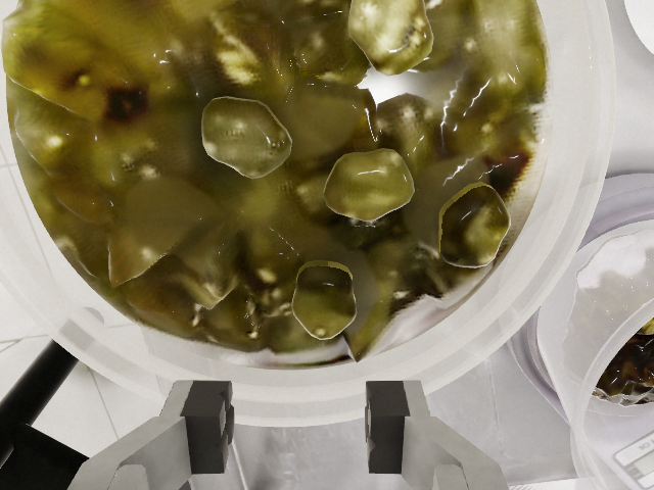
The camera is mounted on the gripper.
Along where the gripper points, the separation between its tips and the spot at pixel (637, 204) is 17 centimetres.
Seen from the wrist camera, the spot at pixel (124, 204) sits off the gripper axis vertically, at 4 centimetres up.
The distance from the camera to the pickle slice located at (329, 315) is 19 centimetres.
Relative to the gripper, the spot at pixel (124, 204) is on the left.
